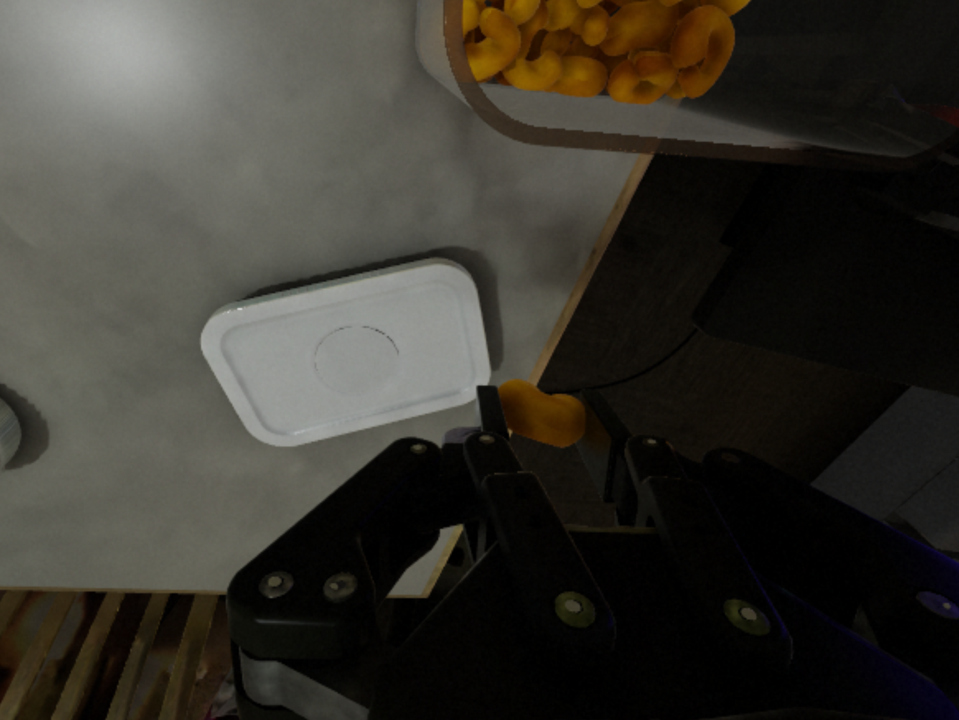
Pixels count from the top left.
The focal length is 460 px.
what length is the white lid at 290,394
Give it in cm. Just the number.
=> 16
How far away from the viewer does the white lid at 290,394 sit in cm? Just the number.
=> 28
